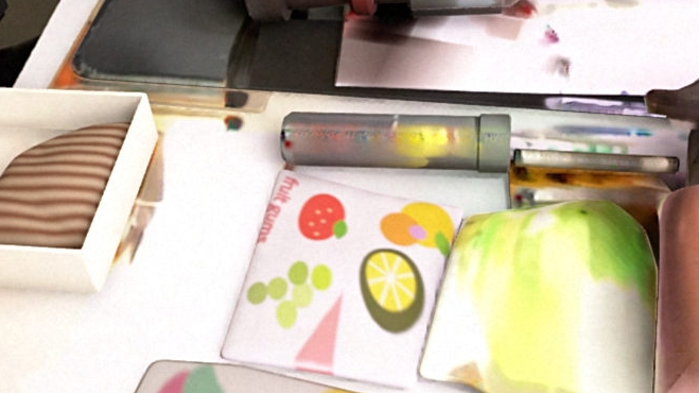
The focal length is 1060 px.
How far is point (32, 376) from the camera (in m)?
0.329
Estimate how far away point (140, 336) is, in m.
0.336
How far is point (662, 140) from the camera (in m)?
0.374
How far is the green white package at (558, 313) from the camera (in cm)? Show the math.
True span ≈ 6.5 cm
Edges: (435, 307), (656, 318)
Span in pixels = √((656 − 435)² + (318 − 307)²) = 221 px
Distance = focal length × true span / span in pixels = 1060 × 6.5 / 221 = 31.2 cm
